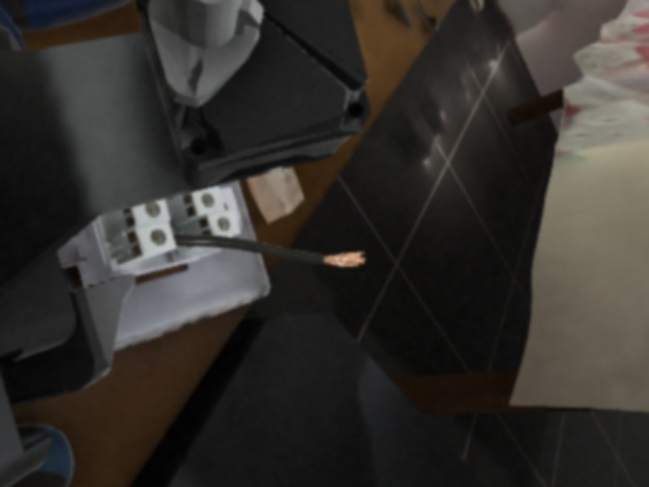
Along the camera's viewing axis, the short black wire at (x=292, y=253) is 21.5 centimeters out.
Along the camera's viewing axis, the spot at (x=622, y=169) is 65.9 centimeters out.
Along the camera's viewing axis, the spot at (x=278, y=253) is 21.0 centimeters out.
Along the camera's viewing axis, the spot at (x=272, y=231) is 27.5 centimeters out.
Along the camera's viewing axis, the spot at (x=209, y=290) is 23.8 centimeters out.
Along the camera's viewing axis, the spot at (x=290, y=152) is 7.9 centimeters out.
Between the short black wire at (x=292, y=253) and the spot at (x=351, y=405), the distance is 41.2 centimeters.
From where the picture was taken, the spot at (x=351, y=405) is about 58.9 centimeters away.
